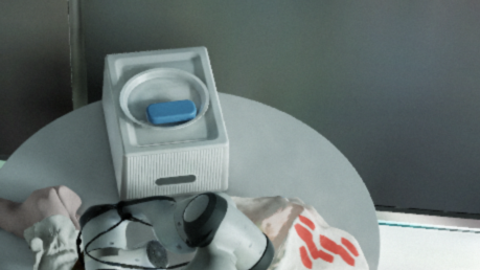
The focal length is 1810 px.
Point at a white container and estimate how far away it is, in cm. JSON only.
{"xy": [169, 82], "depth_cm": 468.6}
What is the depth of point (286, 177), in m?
4.714
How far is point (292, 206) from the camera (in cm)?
445.5
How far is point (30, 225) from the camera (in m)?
4.501
